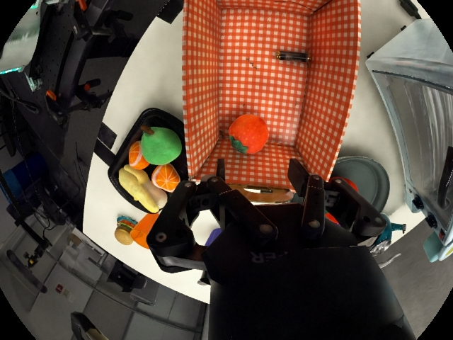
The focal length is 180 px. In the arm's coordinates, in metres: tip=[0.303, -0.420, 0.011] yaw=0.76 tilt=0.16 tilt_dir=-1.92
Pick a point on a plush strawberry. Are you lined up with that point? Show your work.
Plush strawberry: at (244, 133)
Going straight down, the gripper lands at: (256, 140)
Gap right in the image ≈ -0.016 m
Gap up in the image ≈ 0.010 m
Image right, in the arm's axes = (cos(yaw), sin(yaw)) = (cos(0.76), sin(0.76)) = (0.725, 0.689)
Image up, in the arm's axes = (-sin(yaw), cos(yaw)) = (-0.689, 0.725)
Move = gap right × image right + gap up × image up = -0.016 × (0.725, 0.689) + 0.010 × (-0.689, 0.725) = (-0.018, -0.004) m
New position = tip + move = (0.303, -0.420) + (-0.018, -0.004) = (0.285, -0.424) m
Length of the move = √((-0.018)² + (-0.004)²) = 0.018 m
Lined up (within 0.02 m)? 0.018 < 0.02, so yes
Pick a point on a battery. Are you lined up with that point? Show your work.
Battery: at (296, 56)
Going straight down, the gripper lands at: (256, 140)
Gap right in the image ≈ 0.053 m
Gap up in the image ≈ 0.117 m
Image right, in the arm's axes = (cos(yaw), sin(yaw)) = (cos(0.76), sin(0.76)) = (0.725, 0.689)
Image up, in the arm's axes = (-sin(yaw), cos(yaw)) = (-0.689, 0.725)
Move = gap right × image right + gap up × image up = 0.053 × (0.725, 0.689) + 0.117 × (-0.689, 0.725) = (-0.042, 0.121) m
New position = tip + move = (0.303, -0.420) + (-0.042, 0.121) = (0.261, -0.299) m
Length of the move = √((-0.042)² + 0.121²) = 0.128 m
Lined up (within 0.02 m)? 0.128 ≥ 0.02, so no
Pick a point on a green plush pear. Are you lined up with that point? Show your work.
Green plush pear: at (156, 144)
Going straight down, the gripper lands at: (256, 140)
Gap right in the image ≈ -0.132 m
Gap up in the image ≈ -0.001 m
Image right, in the arm's axes = (cos(yaw), sin(yaw)) = (cos(0.76), sin(0.76)) = (0.725, 0.689)
Image up, in the arm's axes = (-sin(yaw), cos(yaw)) = (-0.689, 0.725)
Move = gap right × image right + gap up × image up = -0.132 × (0.725, 0.689) + (-0.001) × (-0.689, 0.725) = (-0.095, -0.092) m
New position = tip + move = (0.303, -0.420) + (-0.095, -0.092) = (0.208, -0.512) m
Length of the move = √((-0.095)² + (-0.092)²) = 0.132 m
Lined up (within 0.02 m)? 0.132 ≥ 0.02, so no
